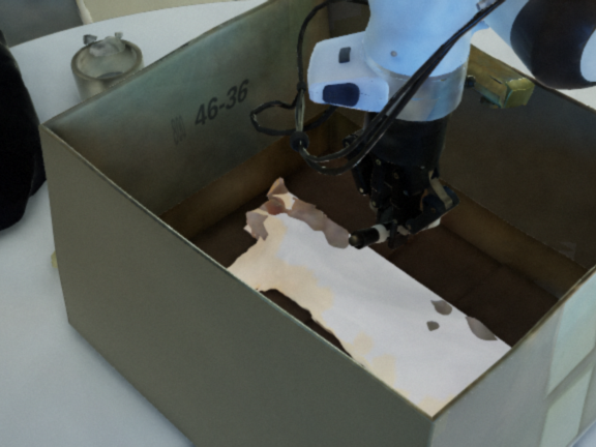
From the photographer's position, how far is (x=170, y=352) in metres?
0.936

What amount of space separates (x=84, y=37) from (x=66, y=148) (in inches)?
20.28

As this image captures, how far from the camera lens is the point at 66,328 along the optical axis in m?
1.105

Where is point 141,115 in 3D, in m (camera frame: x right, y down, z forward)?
(-0.151, -0.104, 1.000)

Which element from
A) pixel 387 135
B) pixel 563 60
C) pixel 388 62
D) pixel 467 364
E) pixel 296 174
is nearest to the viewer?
pixel 563 60

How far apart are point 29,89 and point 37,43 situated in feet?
0.345

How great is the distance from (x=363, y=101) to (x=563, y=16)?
0.599 ft

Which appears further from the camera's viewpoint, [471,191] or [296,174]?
[296,174]

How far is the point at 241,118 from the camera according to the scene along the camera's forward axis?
1.095 m

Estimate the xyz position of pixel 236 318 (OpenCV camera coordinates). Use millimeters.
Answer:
(-48, 75, 813)

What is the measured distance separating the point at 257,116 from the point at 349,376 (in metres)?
0.445

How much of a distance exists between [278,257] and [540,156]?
30.6cm

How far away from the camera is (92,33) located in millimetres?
1488

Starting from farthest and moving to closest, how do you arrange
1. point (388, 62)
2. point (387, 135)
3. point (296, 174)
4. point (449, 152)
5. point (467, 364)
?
point (296, 174), point (449, 152), point (467, 364), point (387, 135), point (388, 62)

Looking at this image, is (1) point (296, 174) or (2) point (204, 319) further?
(1) point (296, 174)

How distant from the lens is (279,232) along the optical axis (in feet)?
3.752

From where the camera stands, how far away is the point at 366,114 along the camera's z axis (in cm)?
89.0

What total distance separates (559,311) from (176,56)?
17.91 inches

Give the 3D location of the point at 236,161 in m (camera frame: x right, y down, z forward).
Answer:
(-0.067, -0.067, 1.120)

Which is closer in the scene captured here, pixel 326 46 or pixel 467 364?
pixel 326 46

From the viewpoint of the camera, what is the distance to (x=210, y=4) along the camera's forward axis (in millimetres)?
1527

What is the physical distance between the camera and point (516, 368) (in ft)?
2.443

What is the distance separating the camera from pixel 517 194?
1.029 m
